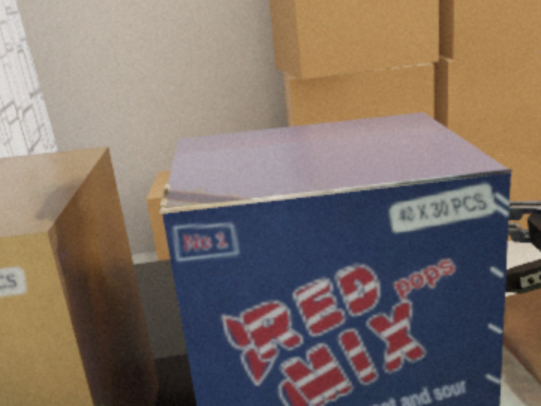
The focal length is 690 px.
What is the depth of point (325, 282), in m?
0.490
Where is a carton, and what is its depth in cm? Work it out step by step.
Pixel: (337, 327)
Endpoints: (182, 332), (504, 286)
Size in pixels = √((504 − 182)² + (332 − 286)²) = 325 px
Actual size ≈ 23.8 cm
Depth = focal length × actual size ÷ size in pixels = 690 × 23.8 ÷ 325 = 50.5 cm
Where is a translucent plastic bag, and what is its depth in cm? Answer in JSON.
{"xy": [532, 399], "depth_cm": 81.5}
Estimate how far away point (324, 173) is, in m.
0.505
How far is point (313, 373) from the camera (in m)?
0.522
